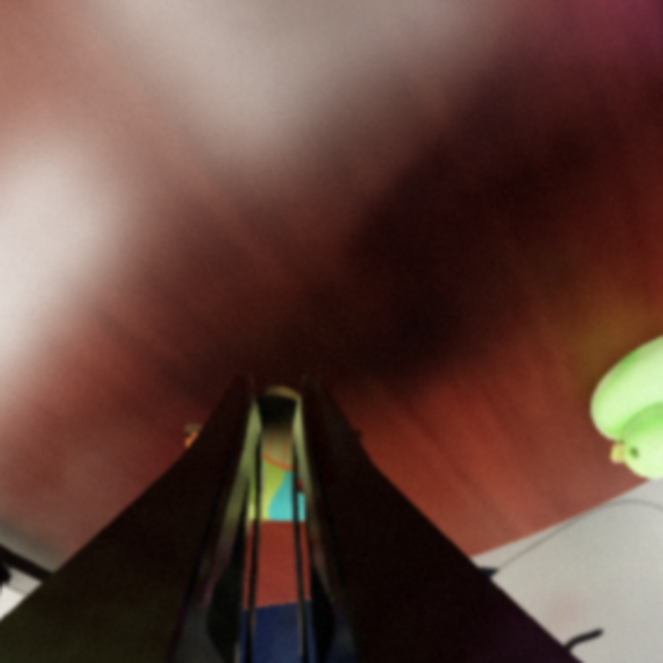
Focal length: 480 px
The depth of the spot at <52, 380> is 0.137 m.
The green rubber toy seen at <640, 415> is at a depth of 0.135 m.
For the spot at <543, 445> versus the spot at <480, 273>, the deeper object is the spot at <543, 445>.
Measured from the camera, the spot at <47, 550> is 0.243 m away.
